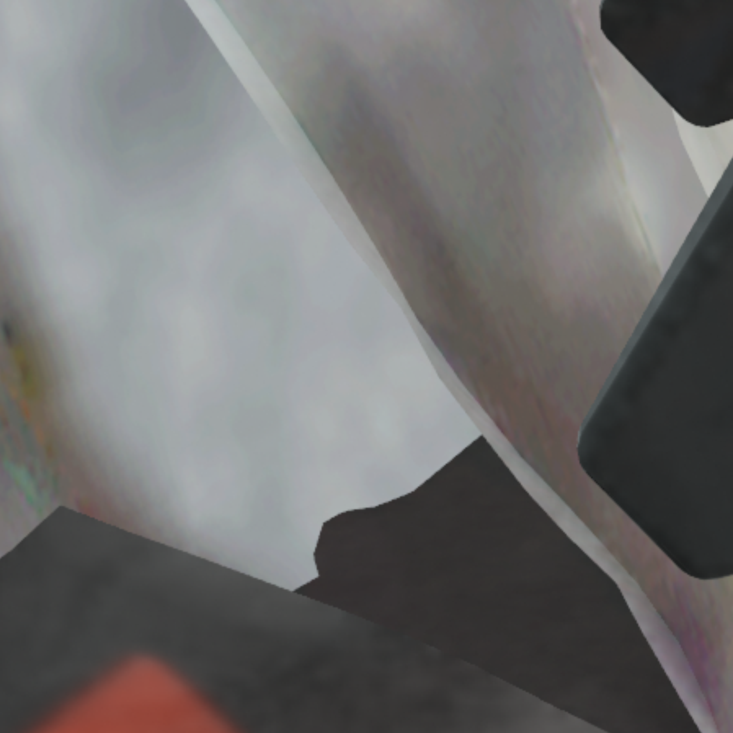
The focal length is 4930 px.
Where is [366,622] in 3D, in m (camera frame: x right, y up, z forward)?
(0.000, -0.027, 0.512)

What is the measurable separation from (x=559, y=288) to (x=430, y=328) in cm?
2.4

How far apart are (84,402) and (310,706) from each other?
13.7 cm

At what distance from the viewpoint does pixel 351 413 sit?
0.661 m

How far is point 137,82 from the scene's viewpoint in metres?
0.624

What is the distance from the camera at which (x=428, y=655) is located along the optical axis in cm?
50.8

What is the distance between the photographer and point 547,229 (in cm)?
53.9

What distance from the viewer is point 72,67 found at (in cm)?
61.5

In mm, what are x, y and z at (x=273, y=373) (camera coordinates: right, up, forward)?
(-12, -1, 652)

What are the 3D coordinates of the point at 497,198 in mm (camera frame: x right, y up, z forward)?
(14, 18, 532)

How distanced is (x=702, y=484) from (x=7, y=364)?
265mm

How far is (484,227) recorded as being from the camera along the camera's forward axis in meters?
0.529

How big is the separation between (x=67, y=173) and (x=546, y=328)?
0.334ft

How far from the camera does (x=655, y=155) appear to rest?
0.562 metres

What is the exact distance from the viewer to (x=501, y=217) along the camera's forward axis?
532 mm

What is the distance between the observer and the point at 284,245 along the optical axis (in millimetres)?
651
